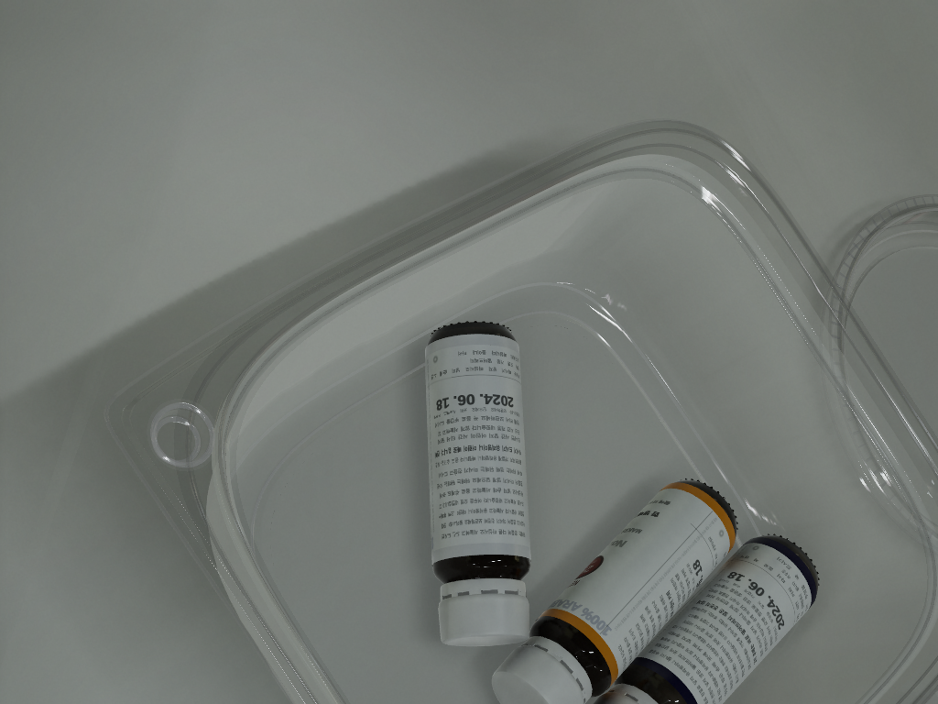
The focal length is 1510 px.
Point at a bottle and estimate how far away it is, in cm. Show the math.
Position in the image: (632, 563)
Edges: (605, 547), (675, 613)
Size in pixels = sqrt((675 - 605)^2 + (613 - 547)^2) = 96 px
True size: about 2.4 cm
Depth = focal length * true size / size in pixels = 1510 * 2.4 / 96 = 37.8 cm
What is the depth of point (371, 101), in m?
0.412
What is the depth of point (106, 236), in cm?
36.5
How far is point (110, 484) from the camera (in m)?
0.348
